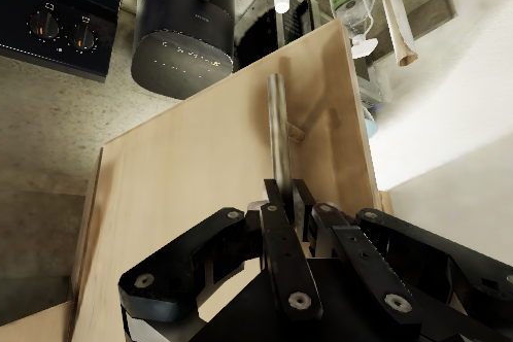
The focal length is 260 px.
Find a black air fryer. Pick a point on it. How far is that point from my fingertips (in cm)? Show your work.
Where the fingertips would meet: pixel (282, 193), depth: about 17.0 cm
Black air fryer: pixel (197, 42), depth: about 63.6 cm
Ahead = object depth - fingertip depth = 63.6 - 17.0 = 46.6 cm
Right of the fingertips: about -12.8 cm
Down from the fingertips: about -29.1 cm
Total distance = sqrt(ahead^2 + right^2 + down^2) = sqrt(46.6^2 + (-12.8)^2 + (-29.1)^2) = 56.4 cm
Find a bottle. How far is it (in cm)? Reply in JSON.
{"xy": [280, 1], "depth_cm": 62.3}
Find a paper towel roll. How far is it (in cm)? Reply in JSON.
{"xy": [392, 14], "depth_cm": 75.2}
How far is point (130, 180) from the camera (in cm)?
35.8
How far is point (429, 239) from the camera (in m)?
0.100
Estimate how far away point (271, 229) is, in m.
0.099
